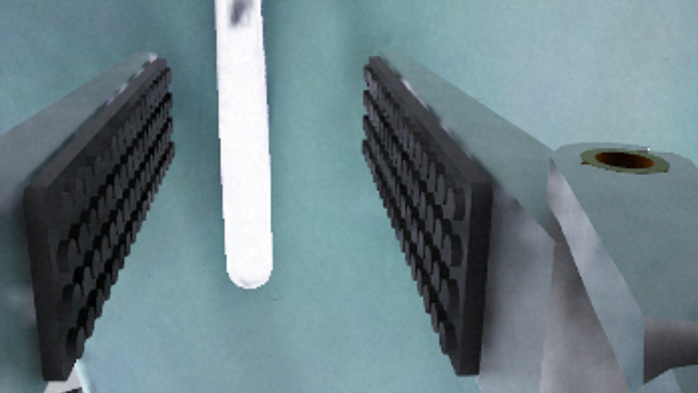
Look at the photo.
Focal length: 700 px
[INFO] farther from lens, the spot at (243, 191) or the spot at (502, 243): The spot at (243, 191)
[INFO] less depth (the spot at (480, 119) vs the spot at (31, 27)): The spot at (480, 119)
[INFO] depth at the spot at (482, 265): 6.7cm
[INFO] camera depth of the spot at (333, 105): 15.7cm
[INFO] distance camera to the spot at (640, 361): 3.3cm
[INFO] the spot at (482, 265) → the spot at (640, 361) length: 3.4cm
